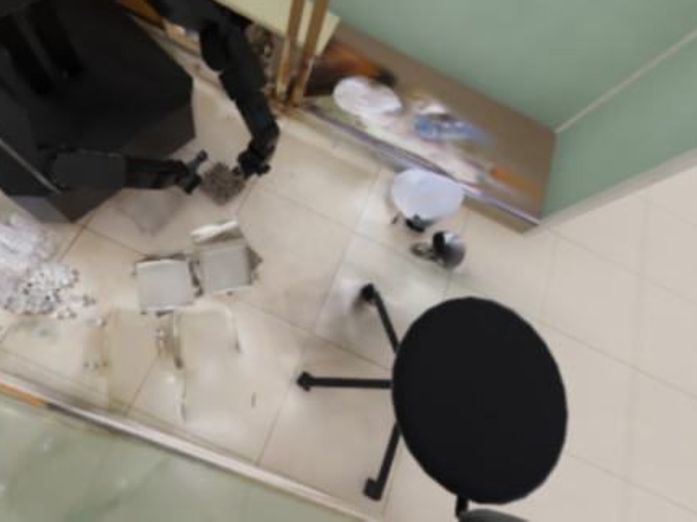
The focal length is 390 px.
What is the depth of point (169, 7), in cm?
91.6
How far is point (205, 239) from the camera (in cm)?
124.4
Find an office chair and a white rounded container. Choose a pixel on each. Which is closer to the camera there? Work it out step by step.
Office chair: at (513, 436), depth: about 81.8 cm
White rounded container: at (438, 195), depth: about 136.0 cm
Compare the depths: 81.8 < 136.0
Answer: office chair
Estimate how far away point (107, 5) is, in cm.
123.5
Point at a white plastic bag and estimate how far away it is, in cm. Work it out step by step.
Location: (355, 88)
Edge pixels: (336, 85), (400, 112)
Span in pixels = sqrt((400 - 336)^2 + (112 - 85)^2) = 69 px
Real span: about 26.3 cm
Distance from the camera = focal length * real span / span in pixels = 390 * 26.3 / 69 = 148.7 cm
